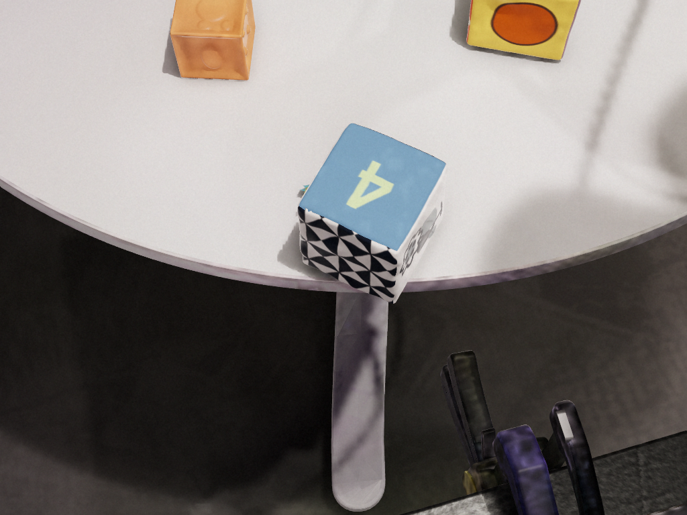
Input: If I'm looking through this camera, how far away is the spot at pixel (376, 434)? Measure in m. Number only.
Output: 1.38
Input: Please estimate how far the spot at pixel (376, 434) lies from the blue-topped patterned cube at (375, 174). Measure in m. Number only.
Output: 0.79
Input: Which sits in front relative to the camera, the blue-topped patterned cube at (375, 174) or the spot at pixel (23, 325)?
Output: blue-topped patterned cube at (375, 174)
Input: Say whether the spot at pixel (303, 4) is located less than 0.4 m from the camera that shot this. (Y/N)
Output: N.
Input: Let me know the depth of the spot at pixel (389, 493). Measure in m. Number only.
Output: 1.37
Input: Given the spot at pixel (649, 169) and the spot at pixel (186, 331), return the one farther from the camera.
Output: spot at pixel (186, 331)
Input: What's the distance to the spot at pixel (446, 309) from the camera position? Measure in m. Number only.
Output: 1.50
